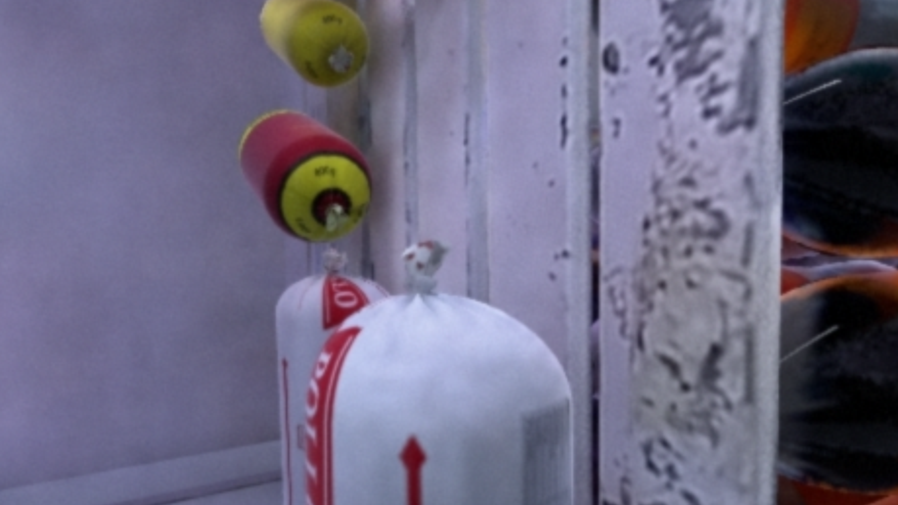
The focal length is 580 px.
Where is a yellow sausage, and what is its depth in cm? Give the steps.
Position in the image: (314, 30)
Endpoints: (285, 62), (344, 4)
Size in the image = sqrt((344 - 285)^2 + (62 - 4)^2) = 83 px
True size: about 4.6 cm
Distance from the camera = focal length * true size / size in the image = 580 * 4.6 / 83 = 32.1 cm
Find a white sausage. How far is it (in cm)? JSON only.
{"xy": [429, 396], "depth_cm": 11.1}
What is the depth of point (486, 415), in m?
0.111
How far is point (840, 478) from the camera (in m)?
0.212
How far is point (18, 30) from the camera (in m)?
0.473
